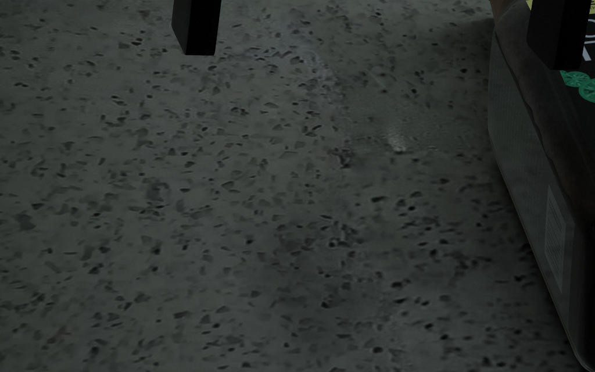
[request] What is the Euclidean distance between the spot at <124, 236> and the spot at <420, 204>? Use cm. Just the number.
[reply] 9.9
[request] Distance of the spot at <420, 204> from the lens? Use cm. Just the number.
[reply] 64.2
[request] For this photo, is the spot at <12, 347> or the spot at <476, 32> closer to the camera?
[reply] spot at <12, 347>
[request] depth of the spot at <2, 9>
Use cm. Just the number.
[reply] 74.9
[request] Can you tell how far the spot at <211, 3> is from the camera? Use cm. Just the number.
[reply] 45.1
